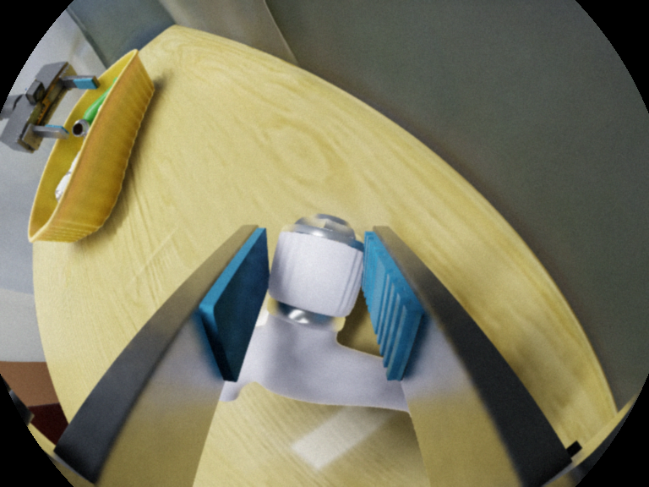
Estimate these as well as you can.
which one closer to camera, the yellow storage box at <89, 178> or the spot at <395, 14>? the spot at <395, 14>
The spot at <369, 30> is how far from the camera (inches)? about 3.6 inches
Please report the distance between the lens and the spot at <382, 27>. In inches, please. about 3.3 inches
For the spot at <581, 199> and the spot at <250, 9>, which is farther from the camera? the spot at <250, 9>
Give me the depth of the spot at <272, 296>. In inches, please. about 3.1 inches
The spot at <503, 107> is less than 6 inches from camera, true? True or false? true
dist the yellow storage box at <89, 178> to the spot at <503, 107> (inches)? about 10.9 inches
